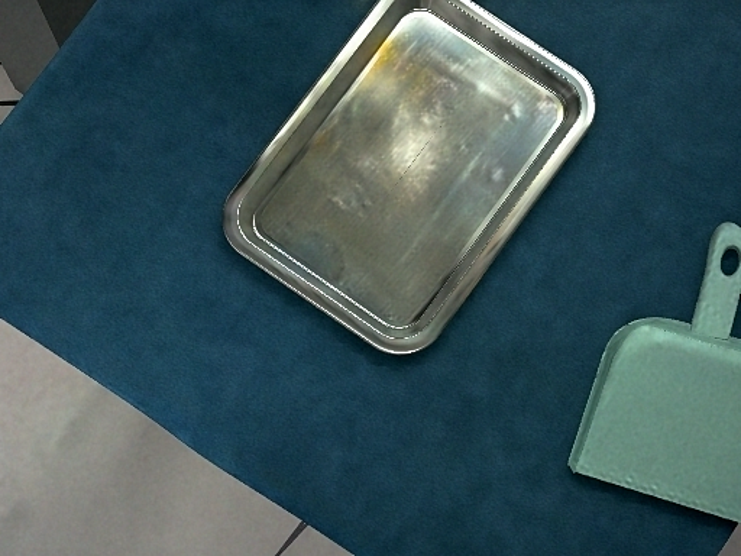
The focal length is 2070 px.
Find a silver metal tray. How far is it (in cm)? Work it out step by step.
Location: (392, 243)
Opposite edges: (308, 300), (508, 24)
Apparent size = √((508 − 308)² + (300 − 24)²) = 341 px
Physical size ≈ 25.5 cm
Distance from the camera = focal length × physical size ÷ apparent size = 2070 × 25.5 ÷ 341 = 154.8 cm
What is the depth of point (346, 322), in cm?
146.9
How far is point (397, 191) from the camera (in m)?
1.507
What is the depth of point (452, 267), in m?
1.491
